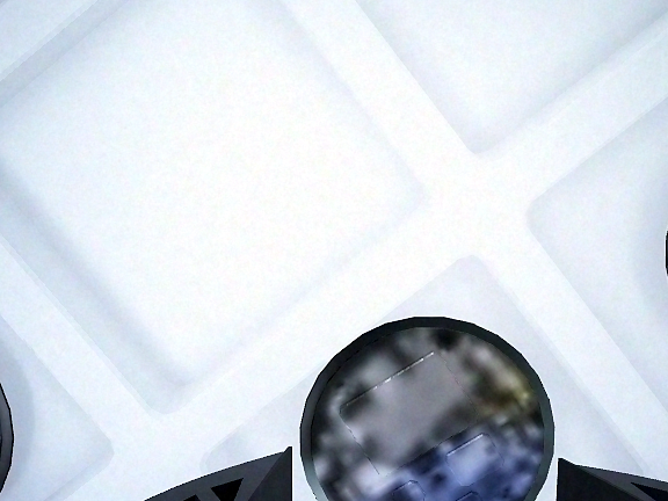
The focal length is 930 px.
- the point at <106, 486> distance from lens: 6.9 inches.
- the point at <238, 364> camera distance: 6.8 inches.
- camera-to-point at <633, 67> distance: 6.5 inches.
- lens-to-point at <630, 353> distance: 7.5 inches.
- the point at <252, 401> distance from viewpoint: 6.8 inches.
